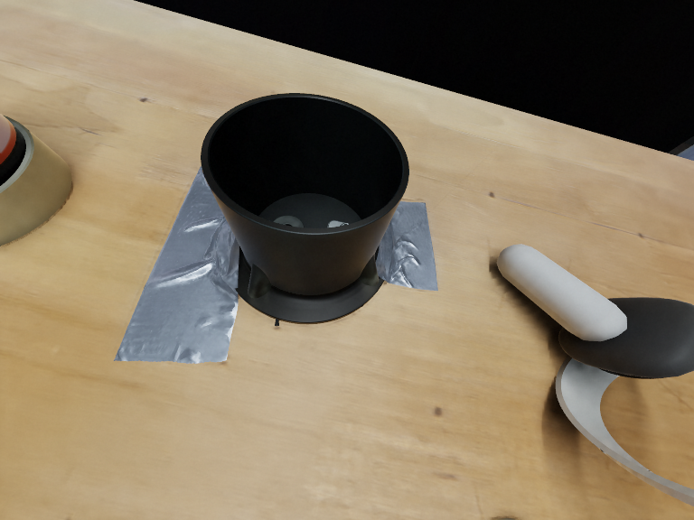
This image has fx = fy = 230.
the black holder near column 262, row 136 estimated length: 4.4in.
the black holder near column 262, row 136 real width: 2.7in.
